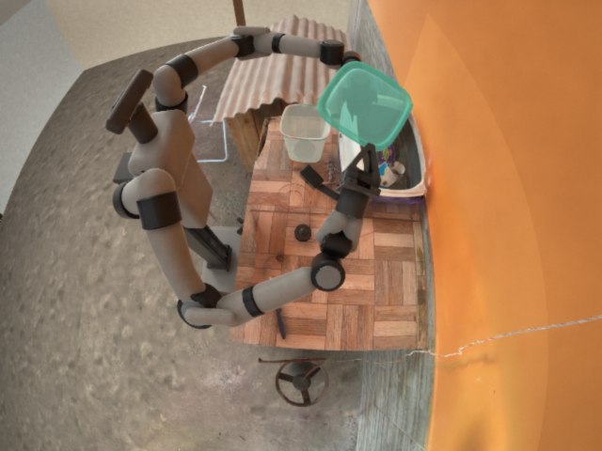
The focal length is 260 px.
Input: For the log: distance between the green container lid at pixel x=369, y=91 and pixel x=230, y=409?
Output: 72.8 in.
Input: Of the translucent food container at pixel x=295, y=122 and the green container lid at pixel x=369, y=91, which is a longer way from the camera?
Output: The translucent food container.
Input: How far away from the viewer does pixel x=532, y=102 sit?
Output: 12.6 in.
Input: Tell me the distance from the viewpoint to pixel x=139, y=77.
Output: 17.2 in.
Input: Say the depth of pixel x=230, y=409.
Output: 55.2 in.
Input: Relative to the camera, is pixel x=555, y=195 nearer than pixel x=519, y=169? (Y/N)
Output: Y.
